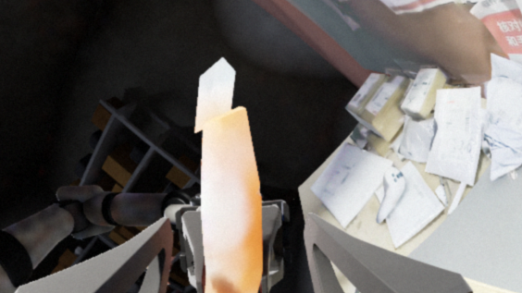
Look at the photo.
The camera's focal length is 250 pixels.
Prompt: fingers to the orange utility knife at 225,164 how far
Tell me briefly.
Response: My estimate: 0.032m.

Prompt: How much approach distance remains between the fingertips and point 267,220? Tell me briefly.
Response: Looks like 0.057m.

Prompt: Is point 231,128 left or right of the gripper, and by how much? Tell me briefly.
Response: Approximately 0.003m left.

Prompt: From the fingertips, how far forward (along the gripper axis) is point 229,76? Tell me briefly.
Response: Roughly 0.050m.

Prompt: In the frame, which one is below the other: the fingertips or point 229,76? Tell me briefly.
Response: The fingertips appear below point 229,76 in the frame.

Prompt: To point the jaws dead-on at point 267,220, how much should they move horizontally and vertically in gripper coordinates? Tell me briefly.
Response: You'd move 0.023m right and 0.045m down.

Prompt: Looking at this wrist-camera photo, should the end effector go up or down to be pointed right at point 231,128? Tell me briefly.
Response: The gripper should go up.

